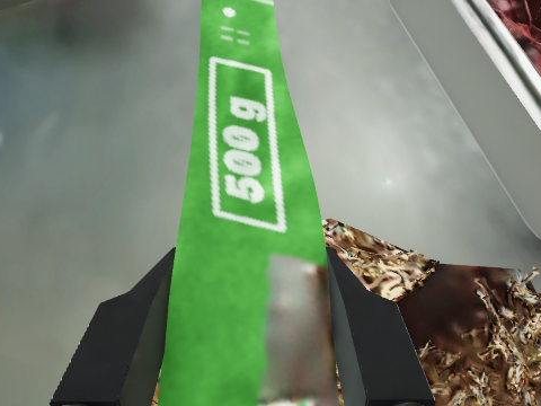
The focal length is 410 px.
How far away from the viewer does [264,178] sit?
138 mm

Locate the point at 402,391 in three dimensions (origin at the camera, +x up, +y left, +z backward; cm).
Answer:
(-3.5, -2.4, -7.6)

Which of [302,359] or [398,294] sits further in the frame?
[398,294]

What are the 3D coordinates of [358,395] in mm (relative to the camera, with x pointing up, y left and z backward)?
(-38, -17, -81)

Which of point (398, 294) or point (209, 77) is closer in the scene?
point (209, 77)

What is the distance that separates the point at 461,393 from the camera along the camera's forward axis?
0.240 metres

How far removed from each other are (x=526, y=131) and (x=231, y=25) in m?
0.185

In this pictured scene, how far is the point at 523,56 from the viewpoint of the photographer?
217mm

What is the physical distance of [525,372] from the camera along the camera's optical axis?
247 mm

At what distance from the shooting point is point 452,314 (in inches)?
10.02

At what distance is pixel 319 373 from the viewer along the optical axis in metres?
0.109

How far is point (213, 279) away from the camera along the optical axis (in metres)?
0.118

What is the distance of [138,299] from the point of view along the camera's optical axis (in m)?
0.097

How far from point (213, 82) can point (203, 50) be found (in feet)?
0.056

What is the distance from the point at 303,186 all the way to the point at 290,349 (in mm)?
52

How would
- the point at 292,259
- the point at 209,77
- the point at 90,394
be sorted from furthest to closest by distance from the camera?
the point at 209,77 → the point at 292,259 → the point at 90,394

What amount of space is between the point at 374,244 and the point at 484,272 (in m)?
0.073
